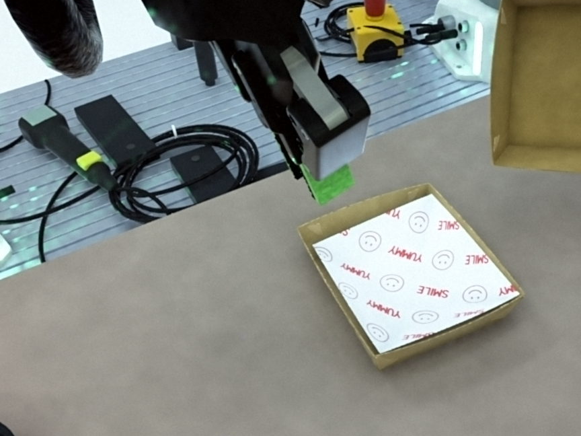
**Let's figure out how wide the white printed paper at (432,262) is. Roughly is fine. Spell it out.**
twelve centimetres

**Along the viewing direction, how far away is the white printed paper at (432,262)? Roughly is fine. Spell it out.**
fifty-five centimetres

